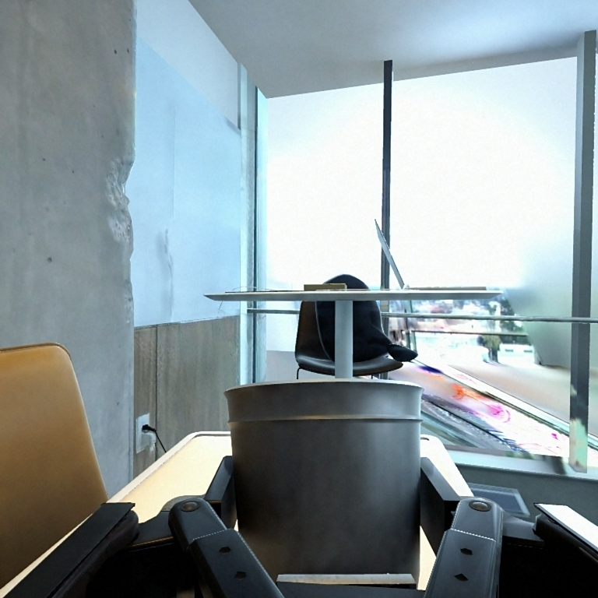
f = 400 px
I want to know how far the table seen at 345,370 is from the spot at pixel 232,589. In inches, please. 48.8 inches
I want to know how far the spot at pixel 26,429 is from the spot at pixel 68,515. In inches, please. 3.9 inches
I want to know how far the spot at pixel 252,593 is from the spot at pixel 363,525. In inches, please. 2.1 inches
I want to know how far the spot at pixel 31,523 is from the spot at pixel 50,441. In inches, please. 2.7 inches
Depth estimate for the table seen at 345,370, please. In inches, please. 50.8 inches
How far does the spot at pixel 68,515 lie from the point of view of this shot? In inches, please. 15.2 inches
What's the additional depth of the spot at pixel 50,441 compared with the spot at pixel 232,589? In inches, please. 12.0 inches
